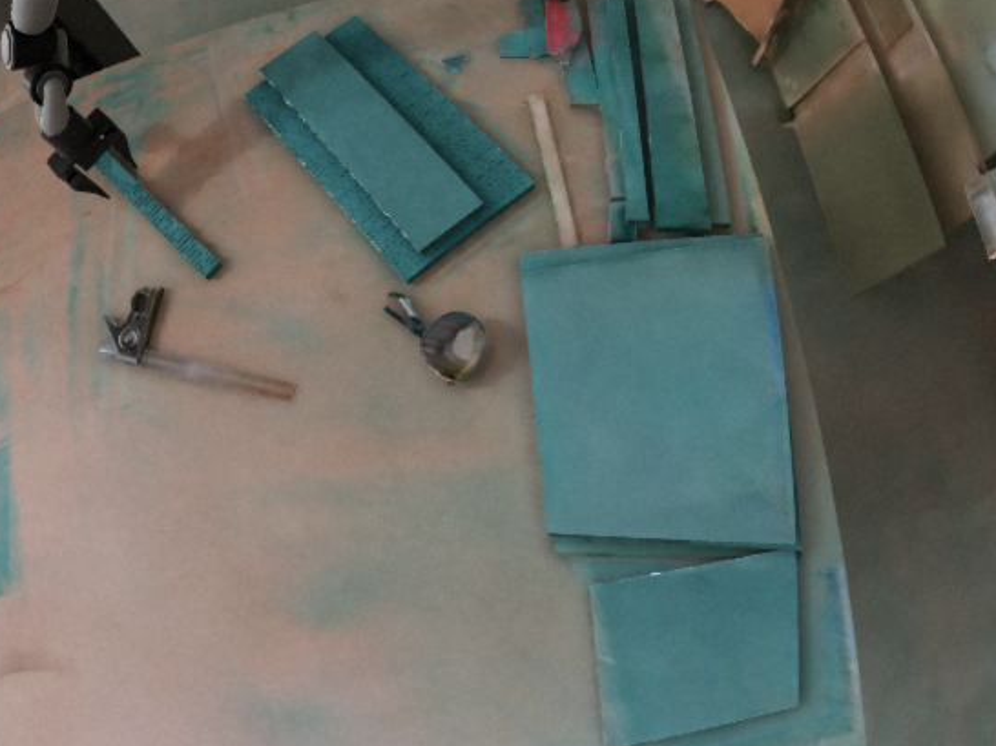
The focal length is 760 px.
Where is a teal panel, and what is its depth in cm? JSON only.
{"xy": [316, 81], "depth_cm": 94.0}
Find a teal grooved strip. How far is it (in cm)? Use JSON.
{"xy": [114, 170], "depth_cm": 96.5}
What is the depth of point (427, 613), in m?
0.907
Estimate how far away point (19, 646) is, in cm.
93.3
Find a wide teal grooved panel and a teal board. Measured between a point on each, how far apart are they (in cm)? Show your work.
Wide teal grooved panel: pixel (416, 108), depth ≈ 94.4 cm
Teal board: pixel (661, 447), depth ≈ 87.1 cm
Gap in the image plane ≈ 55.5 cm
Depth gap = 94.4 - 87.1 = 7.3 cm
Total distance = √(gap in the image plane² + depth gap²) = √(55.5² + 7.3²) = 56.0 cm
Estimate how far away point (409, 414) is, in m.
0.927
